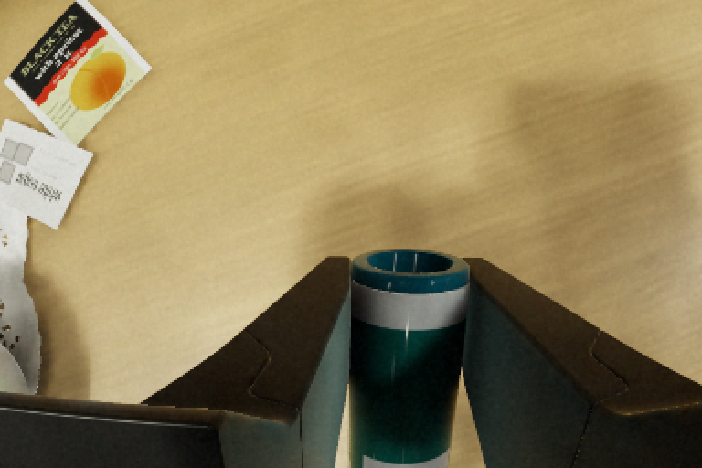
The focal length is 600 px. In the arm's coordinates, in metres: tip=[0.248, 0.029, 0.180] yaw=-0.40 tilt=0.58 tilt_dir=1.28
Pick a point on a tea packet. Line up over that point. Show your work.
Tea packet: pixel (72, 97)
Where the gripper would land: (393, 306)
Offset right in the image ≈ -0.148 m
Offset up in the image ≈ 0.094 m
Image right, in the arm's axes = (cos(yaw), sin(yaw)) = (cos(-0.40), sin(-0.40)) = (0.921, -0.389)
Image up, in the arm's axes = (-sin(yaw), cos(yaw)) = (0.389, 0.921)
Move = offset right × image right + offset up × image up = -0.148 × (0.921, -0.389) + 0.094 × (0.389, 0.921) = (-0.100, 0.144) m
Goal = tip + move = (0.248, 0.029) + (-0.100, 0.144) = (0.148, 0.173) m
Distance to move = √((-0.100)² + 0.144²) = 0.175 m
Lined up before moving (within 0.02 m)? 0.175 ≥ 0.02, so no
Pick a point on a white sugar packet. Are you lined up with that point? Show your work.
White sugar packet: pixel (33, 163)
Where the gripper would land: (393, 306)
Offset right in the image ≈ -0.163 m
Offset up in the image ≈ 0.061 m
Image right, in the arm's axes = (cos(yaw), sin(yaw)) = (cos(-0.40), sin(-0.40)) = (0.921, -0.389)
Image up, in the arm's axes = (-sin(yaw), cos(yaw)) = (0.389, 0.921)
Move = offset right × image right + offset up × image up = -0.163 × (0.921, -0.389) + 0.061 × (0.389, 0.921) = (-0.126, 0.120) m
Goal = tip + move = (0.248, 0.029) + (-0.126, 0.120) = (0.122, 0.149) m
Distance to move = √((-0.126)² + 0.120²) = 0.174 m
Lined up (within 0.02 m)? 0.174 ≥ 0.02, so no
